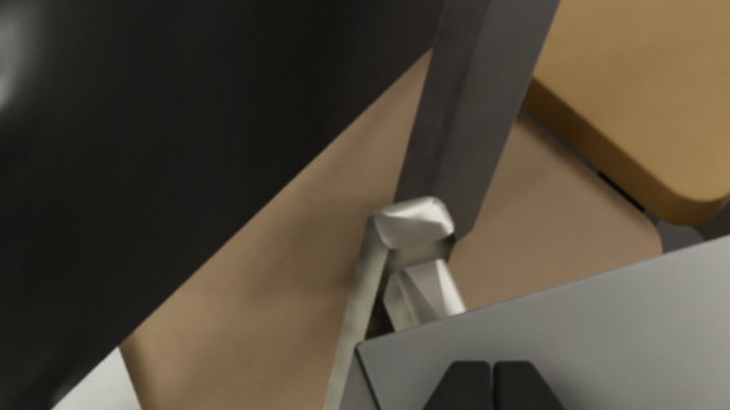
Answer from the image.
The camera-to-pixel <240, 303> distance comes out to 51.5 centimetres.
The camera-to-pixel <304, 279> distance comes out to 52.6 centimetres.
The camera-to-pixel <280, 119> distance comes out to 43.6 centimetres.
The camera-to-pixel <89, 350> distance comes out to 39.8 centimetres.
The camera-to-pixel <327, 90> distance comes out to 46.5 centimetres.
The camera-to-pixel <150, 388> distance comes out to 48.9 centimetres.
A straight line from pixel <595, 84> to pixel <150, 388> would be 27.3 centimetres long.
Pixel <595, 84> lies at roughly 58.7 centimetres from the camera.
